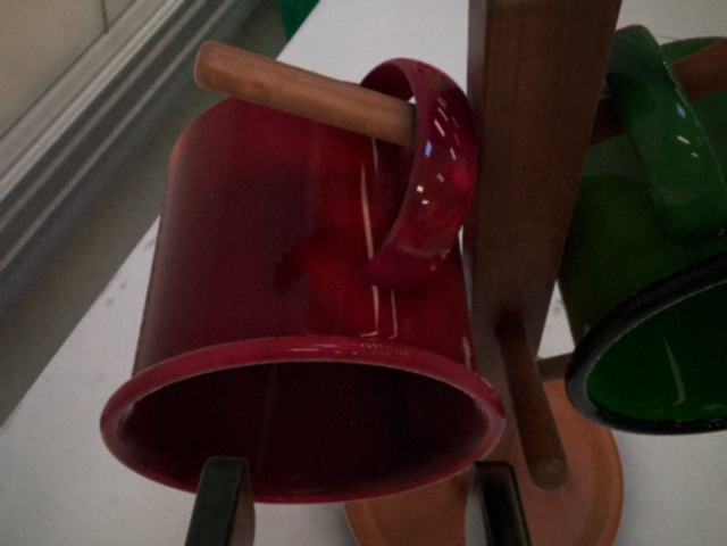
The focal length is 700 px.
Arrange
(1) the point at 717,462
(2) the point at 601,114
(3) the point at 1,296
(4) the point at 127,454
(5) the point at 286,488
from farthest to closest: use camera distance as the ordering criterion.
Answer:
(3) the point at 1,296 > (1) the point at 717,462 > (5) the point at 286,488 > (4) the point at 127,454 > (2) the point at 601,114

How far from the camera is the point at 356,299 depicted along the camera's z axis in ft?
0.496

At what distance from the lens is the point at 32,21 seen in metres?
0.618

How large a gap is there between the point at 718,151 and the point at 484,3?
74 mm

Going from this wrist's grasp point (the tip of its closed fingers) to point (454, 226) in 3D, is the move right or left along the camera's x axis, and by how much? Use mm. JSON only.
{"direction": "right", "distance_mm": 19}

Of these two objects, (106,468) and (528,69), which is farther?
(106,468)

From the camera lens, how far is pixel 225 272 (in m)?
0.157

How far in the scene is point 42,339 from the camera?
0.755 metres

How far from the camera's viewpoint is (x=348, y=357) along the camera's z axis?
5.46 inches

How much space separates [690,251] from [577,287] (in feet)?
0.108

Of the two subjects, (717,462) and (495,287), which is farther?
(717,462)

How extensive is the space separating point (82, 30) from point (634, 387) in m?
0.639

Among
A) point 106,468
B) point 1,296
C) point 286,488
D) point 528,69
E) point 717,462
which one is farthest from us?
point 1,296

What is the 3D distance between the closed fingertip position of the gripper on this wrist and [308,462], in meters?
0.088

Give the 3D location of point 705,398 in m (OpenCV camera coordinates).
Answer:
(0.101, 0.037, 0.207)

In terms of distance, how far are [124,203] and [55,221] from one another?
172 mm

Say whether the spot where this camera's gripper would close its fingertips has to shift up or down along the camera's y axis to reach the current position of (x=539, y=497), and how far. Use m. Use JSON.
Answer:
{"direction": "down", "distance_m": 0.073}

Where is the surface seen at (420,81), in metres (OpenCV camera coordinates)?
(0.012, -0.041, 0.149)

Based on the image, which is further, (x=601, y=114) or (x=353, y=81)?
(x=353, y=81)

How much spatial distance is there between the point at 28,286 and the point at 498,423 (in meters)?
0.571

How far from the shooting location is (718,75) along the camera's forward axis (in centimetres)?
14.2

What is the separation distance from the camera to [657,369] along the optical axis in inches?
8.38

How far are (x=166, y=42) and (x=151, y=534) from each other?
0.493 m

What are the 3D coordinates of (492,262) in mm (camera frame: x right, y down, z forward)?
(33, -3, 182)

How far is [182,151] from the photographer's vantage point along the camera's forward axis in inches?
7.75

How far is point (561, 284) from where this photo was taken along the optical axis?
19.1cm

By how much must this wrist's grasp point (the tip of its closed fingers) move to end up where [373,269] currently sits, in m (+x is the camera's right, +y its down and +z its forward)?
(0.002, -0.041, 0.016)
